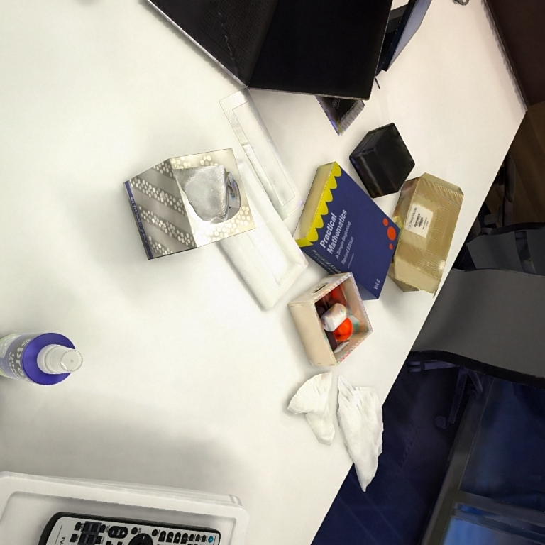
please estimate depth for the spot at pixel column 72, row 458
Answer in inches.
23.9 inches
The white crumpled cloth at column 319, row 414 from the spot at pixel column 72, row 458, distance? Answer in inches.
17.2 inches
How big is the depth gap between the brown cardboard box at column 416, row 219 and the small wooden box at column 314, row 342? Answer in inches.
8.9 inches
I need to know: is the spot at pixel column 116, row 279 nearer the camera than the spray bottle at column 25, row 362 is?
nope
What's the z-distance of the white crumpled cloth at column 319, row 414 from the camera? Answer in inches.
34.7 inches
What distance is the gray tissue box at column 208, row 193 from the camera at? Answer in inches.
24.2 inches
